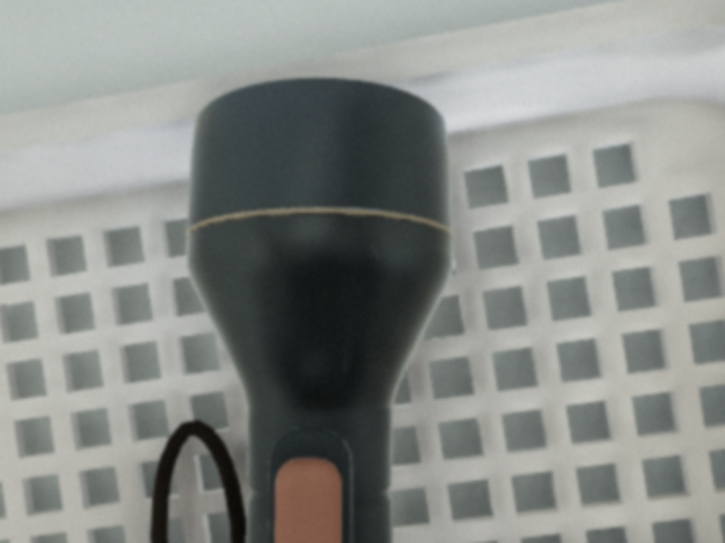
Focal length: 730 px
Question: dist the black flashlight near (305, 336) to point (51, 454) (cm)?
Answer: 8.9 centimeters

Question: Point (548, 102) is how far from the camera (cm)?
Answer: 15.9 centimeters

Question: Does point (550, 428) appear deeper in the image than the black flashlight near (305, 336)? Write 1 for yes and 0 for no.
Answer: 1

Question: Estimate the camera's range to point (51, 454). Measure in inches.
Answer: 6.7 inches

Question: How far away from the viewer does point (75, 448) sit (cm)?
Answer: 16.9 centimeters

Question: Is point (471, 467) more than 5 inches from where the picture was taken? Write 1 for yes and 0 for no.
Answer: 1

